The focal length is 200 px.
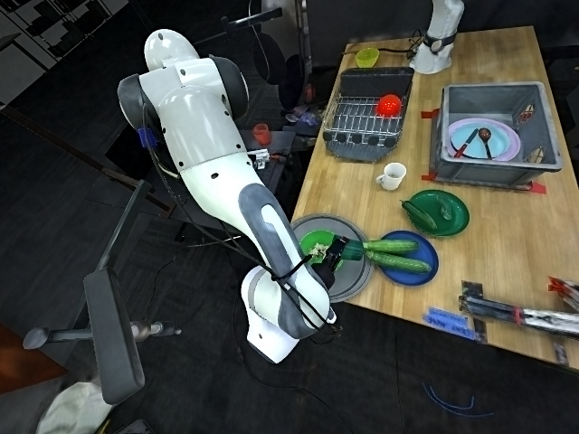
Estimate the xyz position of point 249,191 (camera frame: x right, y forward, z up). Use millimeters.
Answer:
(-56, 275, 36)

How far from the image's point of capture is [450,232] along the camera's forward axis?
662 millimetres

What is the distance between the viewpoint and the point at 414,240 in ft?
2.223

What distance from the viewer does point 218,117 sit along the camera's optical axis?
0.276m

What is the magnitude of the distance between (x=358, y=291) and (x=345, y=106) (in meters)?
0.873

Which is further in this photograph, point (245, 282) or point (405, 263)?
point (405, 263)

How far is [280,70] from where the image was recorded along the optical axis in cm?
134.1

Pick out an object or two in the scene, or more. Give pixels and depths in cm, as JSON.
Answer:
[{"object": "dark green plate", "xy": [459, 213], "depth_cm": 68.3}, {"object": "light blue plate", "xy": [496, 144], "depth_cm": 75.8}, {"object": "gray plastic bin", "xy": [441, 166], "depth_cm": 70.1}, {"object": "dark green cup", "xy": [350, 250], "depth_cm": 55.5}, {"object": "red bowl", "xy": [386, 102], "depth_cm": 85.0}, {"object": "green zucchini", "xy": [407, 246], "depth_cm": 63.4}]

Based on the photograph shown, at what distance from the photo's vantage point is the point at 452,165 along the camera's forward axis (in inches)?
26.83

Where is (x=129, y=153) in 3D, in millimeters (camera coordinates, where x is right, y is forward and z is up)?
(-822, 1014, 328)

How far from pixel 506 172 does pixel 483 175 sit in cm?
5.3

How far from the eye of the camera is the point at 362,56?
1148 mm

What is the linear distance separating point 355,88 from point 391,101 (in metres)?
0.188

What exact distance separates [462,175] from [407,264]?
402 mm

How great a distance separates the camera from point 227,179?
11.01 inches

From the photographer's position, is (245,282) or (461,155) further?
(461,155)

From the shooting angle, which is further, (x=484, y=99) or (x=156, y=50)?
(x=484, y=99)

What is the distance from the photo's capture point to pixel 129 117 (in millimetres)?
315
